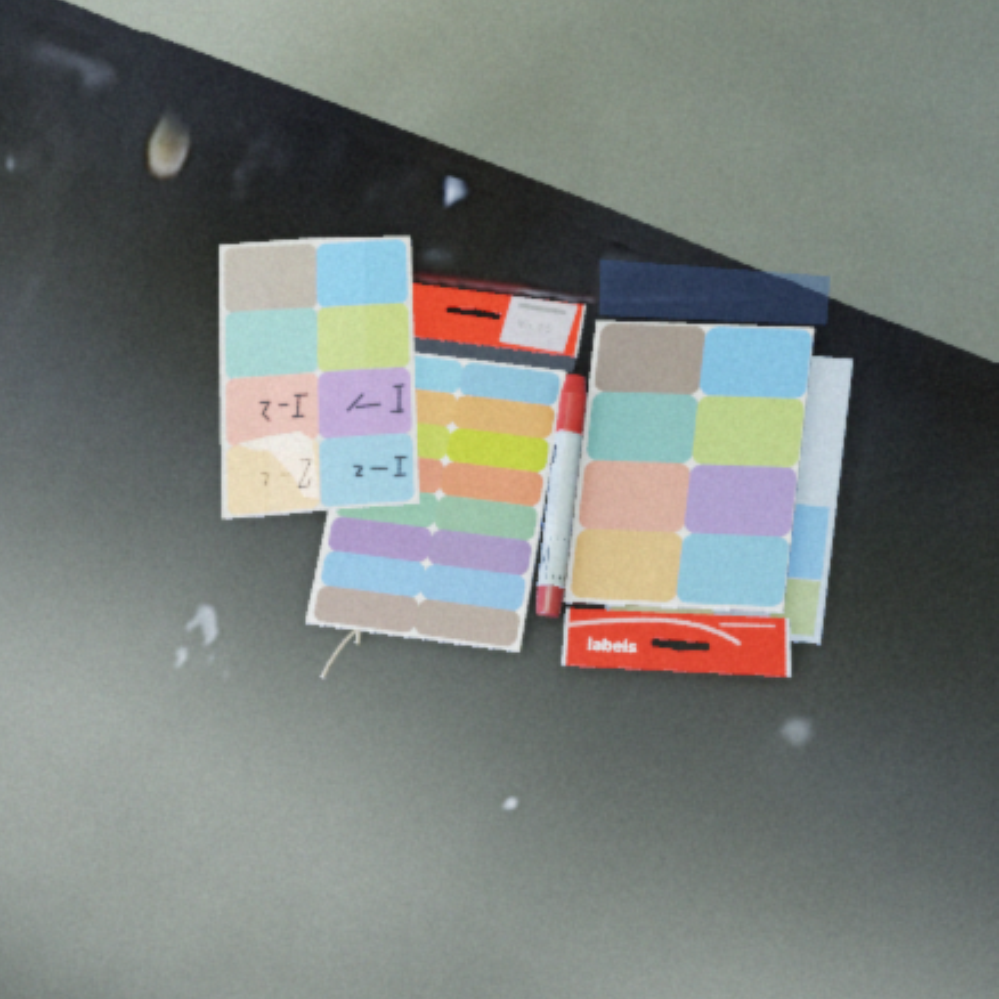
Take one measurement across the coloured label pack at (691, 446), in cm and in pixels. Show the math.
Physical size ≈ 17.4 cm
Edge pixels: (674, 606), (704, 324)
Size in pixels = √((704 − 674)² + (606 − 324)²) = 284 px
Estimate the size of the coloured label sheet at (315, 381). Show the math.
Physical size ≈ 17.4 cm
Edge pixels: (311, 239), (320, 510)
Size in pixels = √((320 − 311)² + (510 − 239)²) = 271 px
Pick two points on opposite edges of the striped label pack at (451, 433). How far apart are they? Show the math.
Physical size ≈ 21.9 cm
Edge pixels: (412, 638), (479, 292)
Size in pixels = √((479 − 412)² + (638 − 292)²) = 352 px
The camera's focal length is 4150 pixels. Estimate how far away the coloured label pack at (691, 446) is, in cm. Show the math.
Distance from the camera = focal length × physical size / size in pixels = 4150 × 17.4 / 284 = 254.3 cm
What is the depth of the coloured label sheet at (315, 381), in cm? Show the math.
Distance from the camera = focal length × physical size / size in pixels = 4150 × 17.4 / 271 = 266.5 cm
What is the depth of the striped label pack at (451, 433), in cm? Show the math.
Distance from the camera = focal length × physical size / size in pixels = 4150 × 21.9 / 352 = 258.2 cm
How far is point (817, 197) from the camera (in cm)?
330.9
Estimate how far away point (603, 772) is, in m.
2.466
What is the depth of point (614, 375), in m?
2.516
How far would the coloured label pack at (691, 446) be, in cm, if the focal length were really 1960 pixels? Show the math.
Distance from the camera = focal length × physical size / size in pixels = 1960 × 17.4 / 284 = 120.1 cm
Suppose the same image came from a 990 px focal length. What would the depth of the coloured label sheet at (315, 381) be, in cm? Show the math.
Distance from the camera = focal length × physical size / size in pixels = 990 × 17.4 / 271 = 63.6 cm
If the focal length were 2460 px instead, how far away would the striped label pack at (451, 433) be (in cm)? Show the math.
Distance from the camera = focal length × physical size / size in pixels = 2460 × 21.9 / 352 = 153.1 cm
